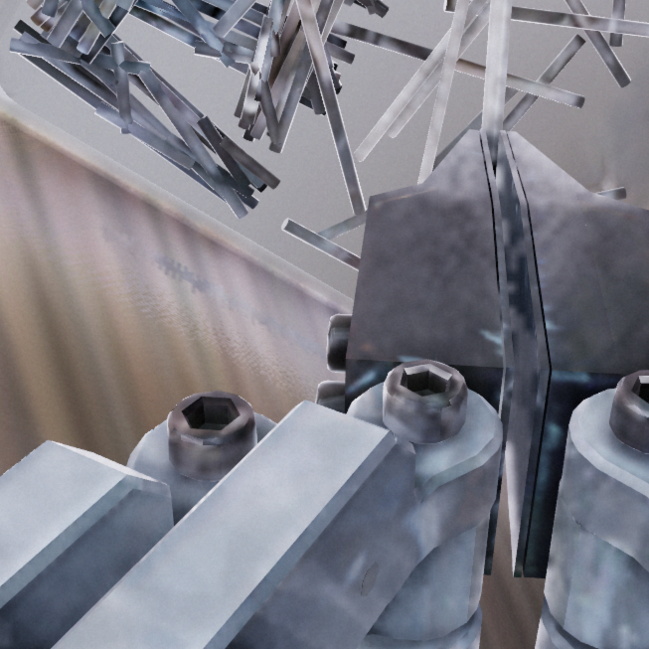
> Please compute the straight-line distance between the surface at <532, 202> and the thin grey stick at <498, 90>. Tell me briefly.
About 3.3 cm apart.
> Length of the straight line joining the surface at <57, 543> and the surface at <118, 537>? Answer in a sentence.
It comes to 0.4 cm.
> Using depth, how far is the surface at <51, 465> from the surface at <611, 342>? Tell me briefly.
Estimated: 4.2 cm.
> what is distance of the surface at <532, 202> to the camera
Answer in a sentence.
It's 9.6 cm away.
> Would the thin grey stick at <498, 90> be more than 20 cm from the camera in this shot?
no
